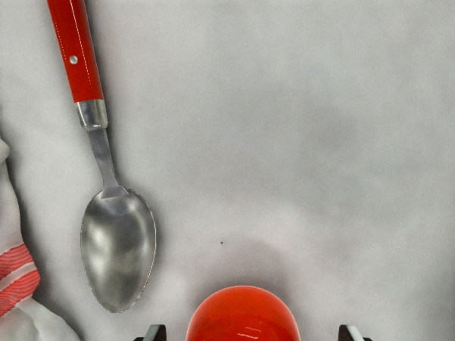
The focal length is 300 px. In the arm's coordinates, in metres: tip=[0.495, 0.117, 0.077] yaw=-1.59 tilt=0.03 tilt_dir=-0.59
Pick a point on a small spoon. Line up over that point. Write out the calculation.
Small spoon: pixel (117, 253)
Going straight down, the gripper lands at: (249, 301)
Error right in the image ≈ -0.073 m
Error up in the image ≈ 0.035 m
Image right, in the arm's axes = (cos(yaw), sin(yaw)) = (cos(-1.59), sin(-1.59)) = (-0.019, -1.000)
Image up, in the arm's axes = (-sin(yaw), cos(yaw)) = (1.000, -0.019)
Move = error right · image right + error up · image up = -0.073 · (-0.019, -1.000) + 0.035 · (1.000, -0.019) = (0.036, 0.072) m
New position = tip + move = (0.495, 0.117) + (0.036, 0.072) = (0.531, 0.189) m
Length of the move = √(0.036² + 0.072²) = 0.080 m
Already lined up (within 0.02 m)? 0.080 ≥ 0.02, so no
